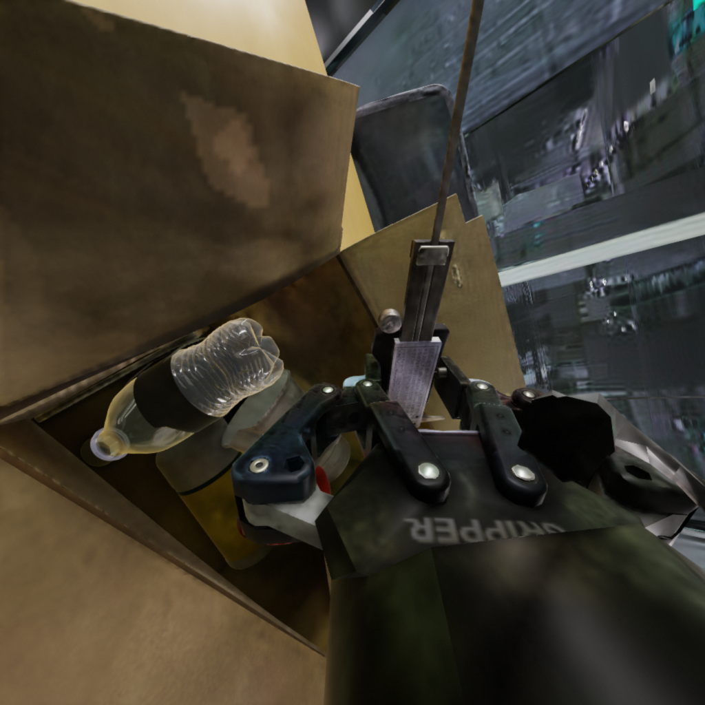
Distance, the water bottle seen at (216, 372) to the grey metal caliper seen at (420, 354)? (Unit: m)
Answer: 0.145 m.
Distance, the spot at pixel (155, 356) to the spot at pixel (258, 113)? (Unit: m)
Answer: 0.251 m.
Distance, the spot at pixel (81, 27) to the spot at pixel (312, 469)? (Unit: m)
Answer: 0.105 m.
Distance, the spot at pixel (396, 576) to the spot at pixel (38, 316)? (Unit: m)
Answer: 0.094 m.
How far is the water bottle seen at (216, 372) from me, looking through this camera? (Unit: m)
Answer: 0.195 m.
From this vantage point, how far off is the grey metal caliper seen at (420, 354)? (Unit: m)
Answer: 0.139 m.
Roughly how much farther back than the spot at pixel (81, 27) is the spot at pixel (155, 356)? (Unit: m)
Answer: 0.212 m.
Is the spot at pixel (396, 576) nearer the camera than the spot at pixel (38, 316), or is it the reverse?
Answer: The spot at pixel (396, 576).
